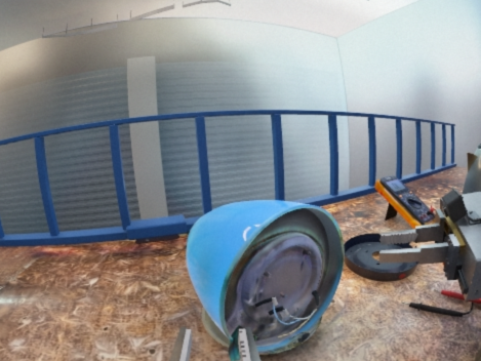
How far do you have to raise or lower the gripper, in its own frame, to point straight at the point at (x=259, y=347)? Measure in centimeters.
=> 7.3 cm down
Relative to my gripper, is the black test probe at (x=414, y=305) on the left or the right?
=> right
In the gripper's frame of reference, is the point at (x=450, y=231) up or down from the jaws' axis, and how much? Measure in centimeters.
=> 4.3 cm up
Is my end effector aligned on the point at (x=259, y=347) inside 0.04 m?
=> no
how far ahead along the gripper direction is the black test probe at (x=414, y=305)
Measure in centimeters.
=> 7.0 cm
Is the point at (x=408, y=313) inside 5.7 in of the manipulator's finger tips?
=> no
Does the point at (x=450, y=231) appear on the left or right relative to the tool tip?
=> right
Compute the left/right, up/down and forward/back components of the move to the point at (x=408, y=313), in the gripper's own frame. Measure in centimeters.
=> 25.0 cm right, 8.2 cm down, 7.0 cm forward
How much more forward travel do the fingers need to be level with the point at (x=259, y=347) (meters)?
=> 0.064 m
